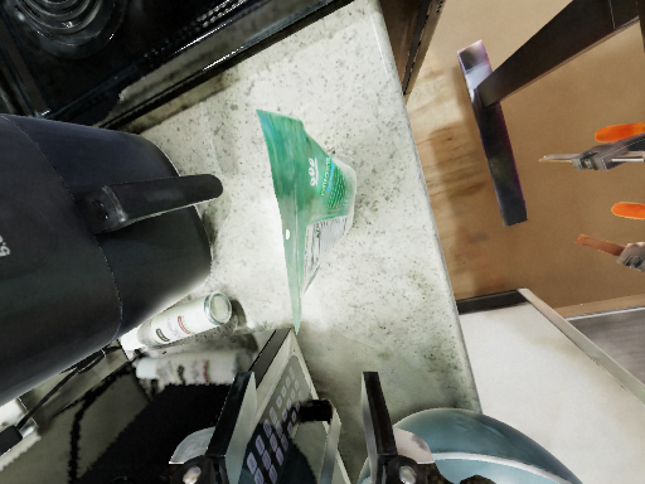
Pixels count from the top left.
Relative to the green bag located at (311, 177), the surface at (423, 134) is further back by 86.8 centimetres.
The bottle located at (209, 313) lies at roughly 38.1 centimetres from the camera.
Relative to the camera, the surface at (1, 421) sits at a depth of 35.1 centimetres.
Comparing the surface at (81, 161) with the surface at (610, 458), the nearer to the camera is the surface at (81, 161).
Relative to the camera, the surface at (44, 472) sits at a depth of 25.9 centimetres.
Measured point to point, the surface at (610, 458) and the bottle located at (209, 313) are 83.0 centimetres apart.
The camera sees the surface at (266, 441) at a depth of 26.5 centimetres.
